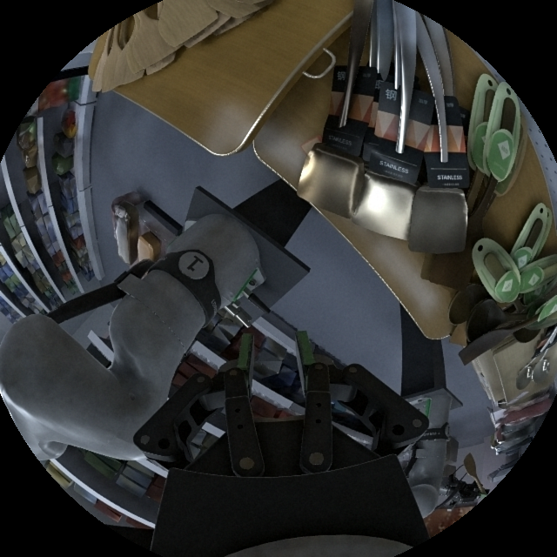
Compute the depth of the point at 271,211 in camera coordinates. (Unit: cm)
47.1 cm
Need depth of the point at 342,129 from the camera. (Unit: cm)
20.1 cm
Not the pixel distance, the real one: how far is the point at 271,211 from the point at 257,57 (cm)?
34.0 cm
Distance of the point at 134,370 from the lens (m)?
0.184 m
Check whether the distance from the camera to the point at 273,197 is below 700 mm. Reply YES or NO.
YES
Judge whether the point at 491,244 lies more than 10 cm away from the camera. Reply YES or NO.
YES
